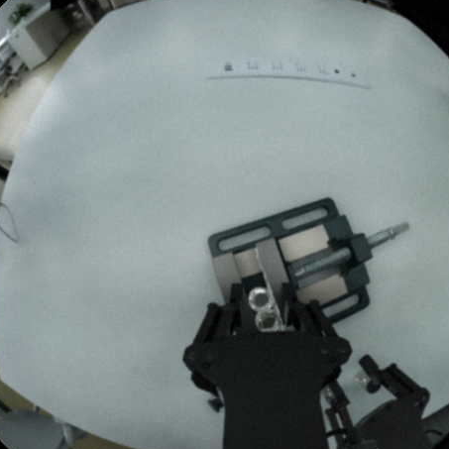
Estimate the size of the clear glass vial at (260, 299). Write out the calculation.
Physical span ≈ 2.0 cm
Endpoints: (249, 299), (273, 299)
Span in pixels = 273 − 249 = 24 px
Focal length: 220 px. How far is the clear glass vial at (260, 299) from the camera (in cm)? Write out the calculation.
Depth = focal length × physical span ÷ span in pixels = 220 × 2.0 ÷ 24 = 18.3 cm
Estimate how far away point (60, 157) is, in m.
0.29
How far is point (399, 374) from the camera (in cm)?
12.8
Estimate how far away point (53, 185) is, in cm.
27.4
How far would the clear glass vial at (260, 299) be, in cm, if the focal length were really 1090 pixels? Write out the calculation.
Depth = focal length × physical span ÷ span in pixels = 1090 × 2.0 ÷ 24 = 90.8 cm
